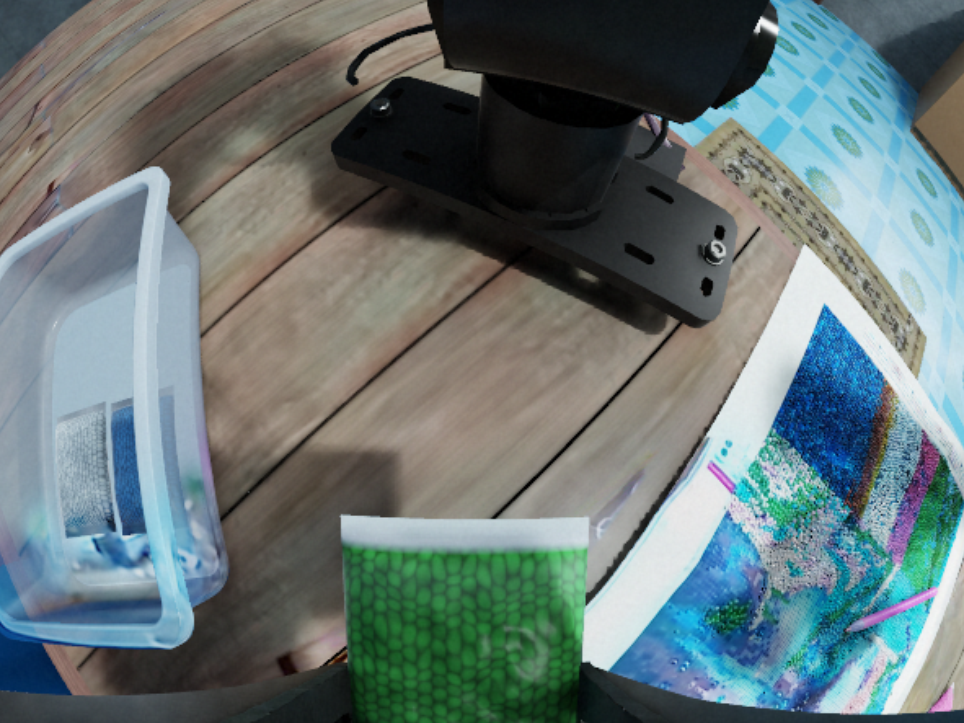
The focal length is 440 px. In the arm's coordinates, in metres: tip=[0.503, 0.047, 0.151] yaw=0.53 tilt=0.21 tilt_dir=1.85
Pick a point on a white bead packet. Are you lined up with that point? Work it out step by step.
White bead packet: at (88, 480)
Spot straight below the gripper: (460, 588)
Error right in the image ≈ -0.194 m
Error up in the image ≈ 0.033 m
Image right, in the arm's axes = (cos(yaw), sin(yaw)) = (cos(0.53), sin(0.53)) = (0.863, 0.506)
Image up, in the arm's axes = (-sin(yaw), cos(yaw)) = (-0.506, 0.863)
Move = error right × image right + error up × image up = -0.194 × (0.863, 0.506) + 0.033 × (-0.506, 0.863) = (-0.184, -0.070) m
New position = tip + move = (0.503, 0.047) + (-0.184, -0.070) = (0.319, -0.023) m
Distance to move = √((-0.184)² + (-0.070)²) = 0.197 m
Lined up (within 0.02 m)? 0.197 ≥ 0.02, so no
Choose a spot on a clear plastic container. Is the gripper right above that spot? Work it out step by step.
Clear plastic container: at (41, 363)
Spot straight below the gripper: (460, 588)
Error right in the image ≈ -0.267 m
Error up in the image ≈ 0.098 m
Image right, in the arm's axes = (cos(yaw), sin(yaw)) = (cos(0.53), sin(0.53)) = (0.863, 0.506)
Image up, in the arm's axes = (-sin(yaw), cos(yaw)) = (-0.506, 0.863)
Move = error right × image right + error up × image up = -0.267 × (0.863, 0.506) + 0.098 × (-0.506, 0.863) = (-0.280, -0.051) m
New position = tip + move = (0.503, 0.047) + (-0.280, -0.051) = (0.223, -0.004) m
Distance to move = √((-0.280)² + (-0.051)²) = 0.285 m
Lined up (within 0.02 m)? 0.285 ≥ 0.02, so no
